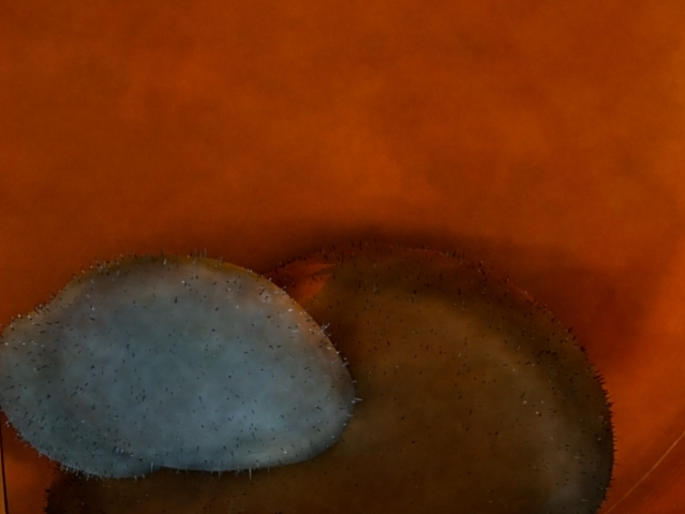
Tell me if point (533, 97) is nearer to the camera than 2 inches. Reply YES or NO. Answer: NO
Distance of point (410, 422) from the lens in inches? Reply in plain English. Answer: Point (410, 422) sits about 4.5 inches away.
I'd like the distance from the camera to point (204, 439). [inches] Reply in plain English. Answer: 4.3 inches or so.
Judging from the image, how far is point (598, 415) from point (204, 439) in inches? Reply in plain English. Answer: Approximately 1.3 inches.
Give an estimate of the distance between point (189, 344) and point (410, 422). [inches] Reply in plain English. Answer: Best guess: 0.7 inches.
